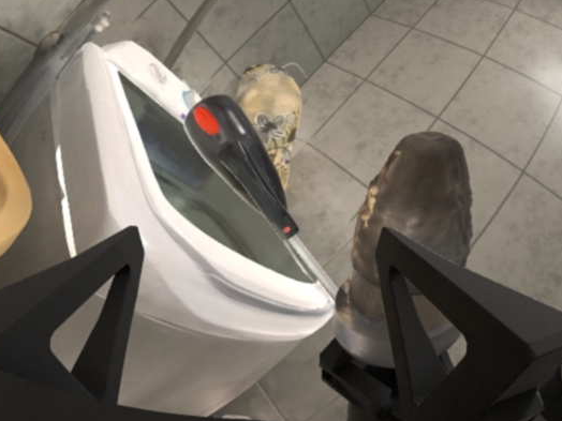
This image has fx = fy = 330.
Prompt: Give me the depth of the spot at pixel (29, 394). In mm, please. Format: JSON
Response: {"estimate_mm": 35}

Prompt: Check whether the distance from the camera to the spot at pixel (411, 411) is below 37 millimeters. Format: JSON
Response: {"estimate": false}

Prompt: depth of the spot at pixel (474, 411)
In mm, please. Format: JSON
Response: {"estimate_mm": 56}

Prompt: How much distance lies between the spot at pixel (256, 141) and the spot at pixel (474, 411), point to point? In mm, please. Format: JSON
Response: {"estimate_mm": 530}

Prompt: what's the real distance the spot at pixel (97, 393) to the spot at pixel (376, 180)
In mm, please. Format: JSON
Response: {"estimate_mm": 177}

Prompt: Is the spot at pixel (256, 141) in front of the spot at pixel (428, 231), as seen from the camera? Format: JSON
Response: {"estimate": false}

